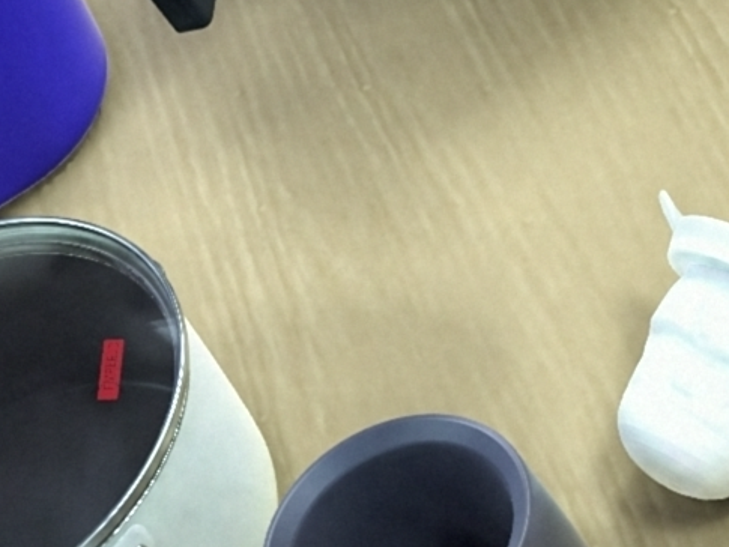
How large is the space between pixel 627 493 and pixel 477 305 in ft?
0.350

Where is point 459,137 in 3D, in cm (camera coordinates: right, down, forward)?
(3.4, -4.8, 124.7)

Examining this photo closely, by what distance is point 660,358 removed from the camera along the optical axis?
1079 mm

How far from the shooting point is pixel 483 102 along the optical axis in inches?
49.33

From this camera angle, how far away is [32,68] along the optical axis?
1.286 meters

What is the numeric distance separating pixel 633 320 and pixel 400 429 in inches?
5.08

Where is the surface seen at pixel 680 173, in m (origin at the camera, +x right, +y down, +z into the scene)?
(0.107, -0.034, 1.194)

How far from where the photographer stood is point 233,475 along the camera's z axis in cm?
112.6

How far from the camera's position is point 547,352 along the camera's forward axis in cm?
116.6

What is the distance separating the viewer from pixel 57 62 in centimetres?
129.7

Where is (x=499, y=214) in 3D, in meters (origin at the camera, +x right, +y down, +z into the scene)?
(0.047, -0.021, 1.215)

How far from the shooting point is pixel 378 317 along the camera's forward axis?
3.958 ft

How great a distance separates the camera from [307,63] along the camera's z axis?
1.303 metres

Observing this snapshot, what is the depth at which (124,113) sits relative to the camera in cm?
132.6
